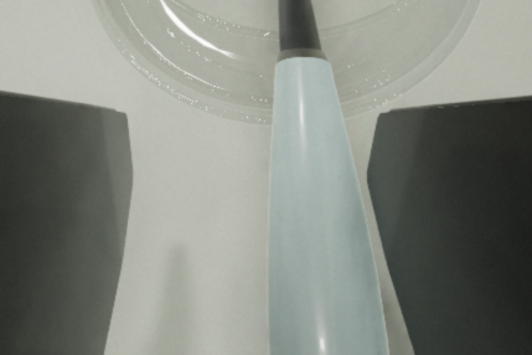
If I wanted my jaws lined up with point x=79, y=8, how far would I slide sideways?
To be in line with point x=79, y=8, the fingertips should slide 0.037 m to the left.
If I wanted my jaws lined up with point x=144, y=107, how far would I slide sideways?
To be in line with point x=144, y=107, the fingertips should slide 0.020 m to the left.
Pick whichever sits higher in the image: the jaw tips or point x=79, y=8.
Point x=79, y=8 is higher in the image.
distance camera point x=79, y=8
The depth of point x=79, y=8 is 0.159 m.
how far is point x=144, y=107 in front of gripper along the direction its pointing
In the pointing direction, the distance still to close between the jaws and point x=144, y=107 is 0.050 m.
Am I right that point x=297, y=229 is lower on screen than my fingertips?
Yes.
